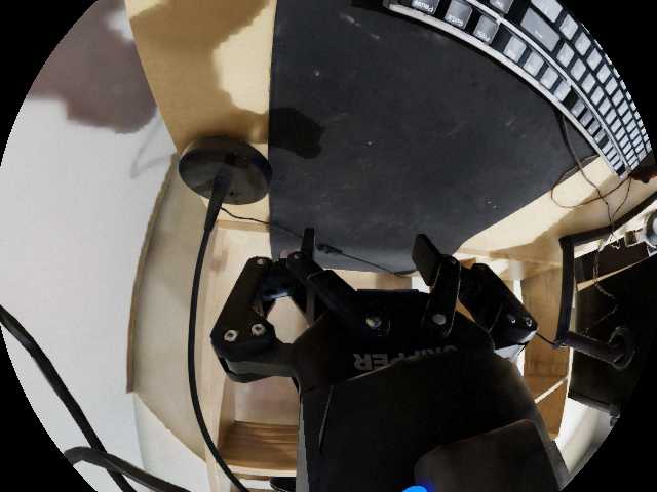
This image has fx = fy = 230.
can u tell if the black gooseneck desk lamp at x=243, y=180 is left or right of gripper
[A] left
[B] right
[A]
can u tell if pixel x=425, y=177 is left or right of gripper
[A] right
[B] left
[A]
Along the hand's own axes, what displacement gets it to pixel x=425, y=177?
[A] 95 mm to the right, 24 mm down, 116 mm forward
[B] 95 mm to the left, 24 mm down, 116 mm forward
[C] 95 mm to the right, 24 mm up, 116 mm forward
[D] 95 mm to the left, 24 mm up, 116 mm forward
[C]
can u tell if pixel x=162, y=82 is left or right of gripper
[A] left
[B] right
[A]
